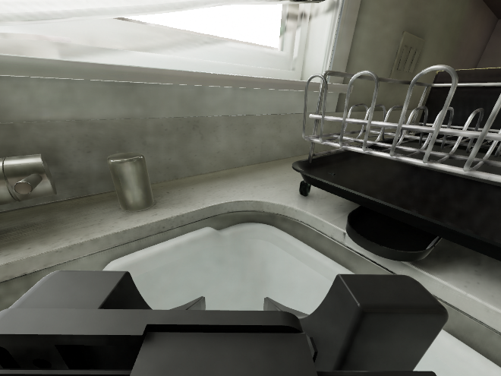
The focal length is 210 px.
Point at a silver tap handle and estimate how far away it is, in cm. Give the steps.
Position in the image: (33, 169)
Opposite edges: (25, 155), (33, 198)
Size in the image = sqrt((33 - 25)**2 + (198 - 155)**2) = 44 px
Actual size ~ 4.3 cm
Distance from the camera = focal length * actual size / size in the image = 210 * 4.3 / 44 = 20.5 cm
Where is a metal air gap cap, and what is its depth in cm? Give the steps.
Position in the image: (137, 181)
Opposite edges: (124, 152), (136, 210)
Size in the image = sqrt((136 - 124)**2 + (210 - 152)**2) = 59 px
Actual size ~ 7.4 cm
Distance from the camera = focal length * actual size / size in the image = 210 * 7.4 / 59 = 26.3 cm
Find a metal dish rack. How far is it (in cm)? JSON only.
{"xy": [394, 156], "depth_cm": 19.9}
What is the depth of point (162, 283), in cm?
26.5
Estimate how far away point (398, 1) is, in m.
0.551
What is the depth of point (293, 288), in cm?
29.9
